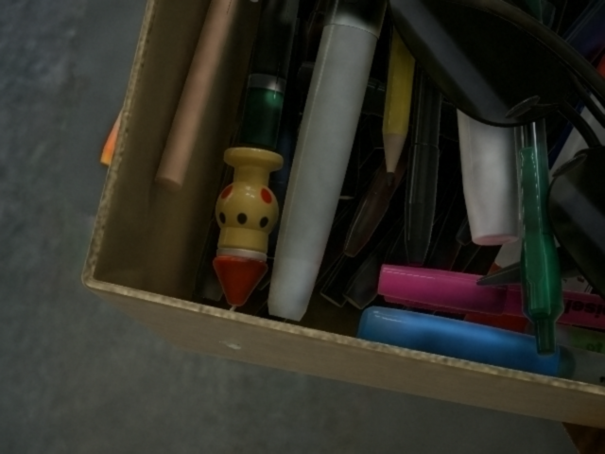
### Where along the depth axis is the marker near <289, 296>, counting from the camera? I need it in metres.
The camera is 0.298 m from the marker near <289, 296>.

### Please tell me the depth of the black pen near <419, 154> as seen from the camera. I need it in metres.
Approximately 0.300 m.

### What's the range from the camera to the spot at <458, 262>? I need it in metres.
It's roughly 0.331 m from the lens.

### Which is farther away in this picture, the spot at <233, 386> or the yellow pencil near <406, 72>?
The spot at <233, 386>, I'd say.

